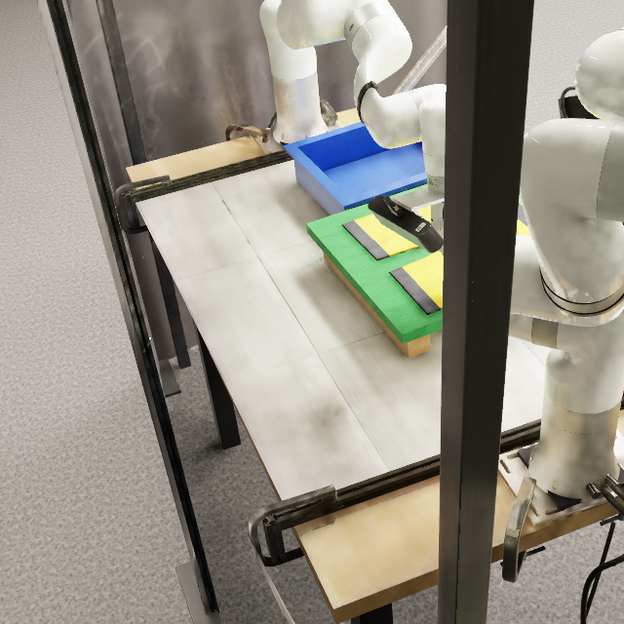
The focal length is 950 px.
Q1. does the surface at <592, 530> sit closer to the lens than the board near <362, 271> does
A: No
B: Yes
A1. A

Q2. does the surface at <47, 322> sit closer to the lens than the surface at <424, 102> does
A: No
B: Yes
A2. A

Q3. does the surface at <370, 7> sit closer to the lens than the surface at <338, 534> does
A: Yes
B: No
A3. B

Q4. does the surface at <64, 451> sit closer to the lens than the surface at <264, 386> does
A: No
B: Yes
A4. A

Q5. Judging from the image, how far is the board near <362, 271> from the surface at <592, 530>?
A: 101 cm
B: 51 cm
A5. A

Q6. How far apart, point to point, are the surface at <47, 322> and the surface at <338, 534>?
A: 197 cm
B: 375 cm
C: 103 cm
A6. A

